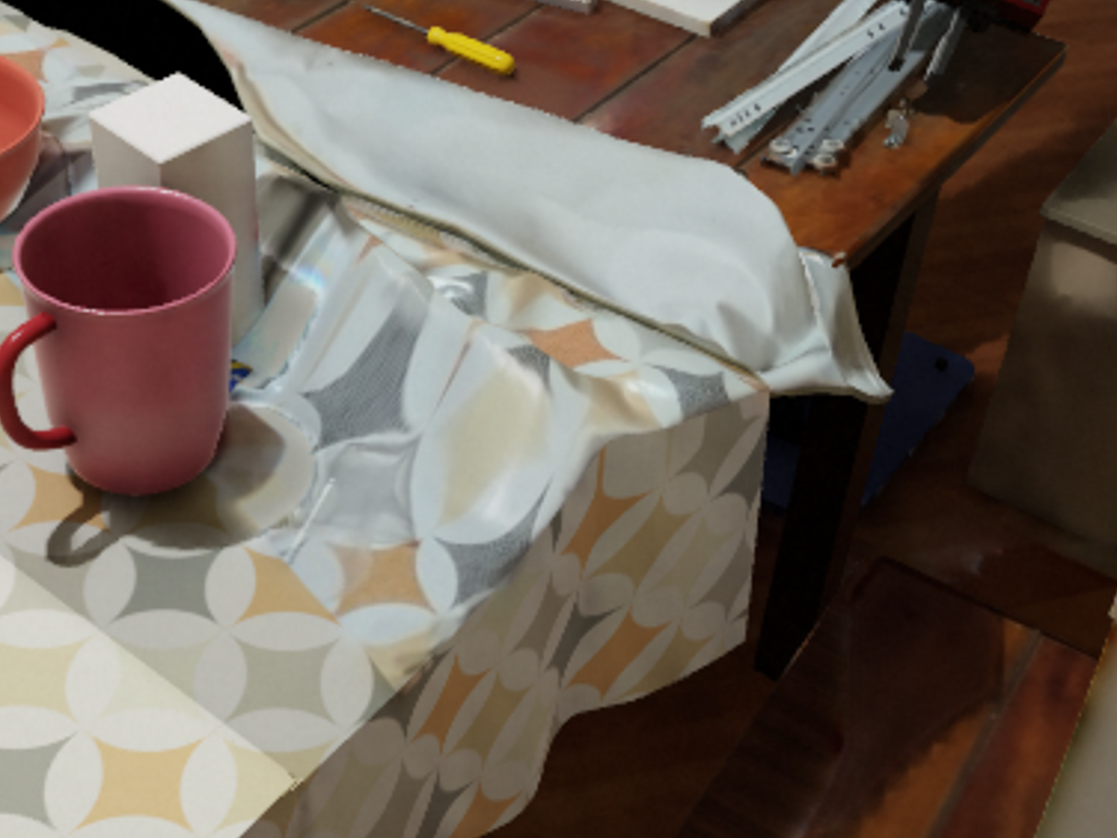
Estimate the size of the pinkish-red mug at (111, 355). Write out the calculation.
Physical span ≈ 17.9 cm
Edge pixels: (102, 489), (124, 187)
Apparent span = √((124 − 102)² + (489 − 187)²) = 303 px
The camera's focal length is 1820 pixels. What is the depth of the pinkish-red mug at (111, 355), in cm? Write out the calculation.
Distance from the camera = focal length × physical span / apparent span = 1820 × 17.9 / 303 = 107.5 cm
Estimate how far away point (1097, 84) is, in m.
3.121
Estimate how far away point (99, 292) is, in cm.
110.4
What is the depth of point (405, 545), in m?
1.061
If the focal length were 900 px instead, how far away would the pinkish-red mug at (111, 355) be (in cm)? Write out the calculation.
Distance from the camera = focal length × physical span / apparent span = 900 × 17.9 / 303 = 53.2 cm
